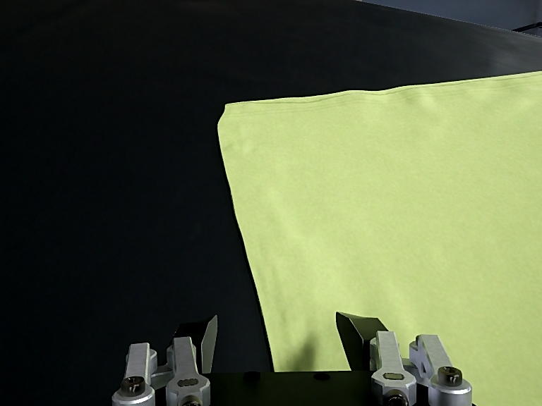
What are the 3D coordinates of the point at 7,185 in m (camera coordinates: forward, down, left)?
(0.331, -0.013, 0.184)

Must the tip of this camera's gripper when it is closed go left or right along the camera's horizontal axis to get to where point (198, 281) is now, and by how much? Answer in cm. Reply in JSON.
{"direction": "left", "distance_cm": 4.5}

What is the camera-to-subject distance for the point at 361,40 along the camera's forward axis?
48.1 centimetres

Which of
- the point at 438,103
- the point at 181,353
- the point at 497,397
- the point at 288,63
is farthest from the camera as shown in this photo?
the point at 288,63

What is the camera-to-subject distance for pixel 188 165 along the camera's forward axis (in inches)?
13.61

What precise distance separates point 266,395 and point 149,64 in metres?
0.39

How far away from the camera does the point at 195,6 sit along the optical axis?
542 mm

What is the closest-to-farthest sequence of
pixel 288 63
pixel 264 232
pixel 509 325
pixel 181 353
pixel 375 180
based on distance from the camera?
pixel 181 353 → pixel 509 325 → pixel 264 232 → pixel 375 180 → pixel 288 63

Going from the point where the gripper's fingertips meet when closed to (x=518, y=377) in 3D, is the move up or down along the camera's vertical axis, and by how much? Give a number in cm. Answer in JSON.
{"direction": "down", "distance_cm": 2.9}

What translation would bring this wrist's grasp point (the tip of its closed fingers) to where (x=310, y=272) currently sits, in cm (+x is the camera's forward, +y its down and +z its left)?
(4.2, -1.7, -2.0)

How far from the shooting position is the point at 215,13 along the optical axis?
528 millimetres

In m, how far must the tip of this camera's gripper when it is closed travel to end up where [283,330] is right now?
0.02

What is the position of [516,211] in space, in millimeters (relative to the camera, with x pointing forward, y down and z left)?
(308, 6, -160)

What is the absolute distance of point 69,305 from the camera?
262 millimetres

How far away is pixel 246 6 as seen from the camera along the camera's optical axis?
0.54m

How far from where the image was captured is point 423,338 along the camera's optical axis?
146mm

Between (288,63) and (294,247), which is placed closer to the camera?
(294,247)

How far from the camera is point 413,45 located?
1.552 ft

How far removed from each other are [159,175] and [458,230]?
0.20m

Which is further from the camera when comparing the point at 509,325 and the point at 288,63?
the point at 288,63

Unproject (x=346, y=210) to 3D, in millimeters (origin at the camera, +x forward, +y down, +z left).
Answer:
(309, 5, -50)

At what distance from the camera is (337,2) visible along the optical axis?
546 millimetres

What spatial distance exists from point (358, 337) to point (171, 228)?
0.529 feet

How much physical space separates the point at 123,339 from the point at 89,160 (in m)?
0.16

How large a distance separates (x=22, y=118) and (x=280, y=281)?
0.27 meters

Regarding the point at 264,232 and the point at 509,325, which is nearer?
the point at 509,325

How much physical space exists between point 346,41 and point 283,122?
15.7 cm
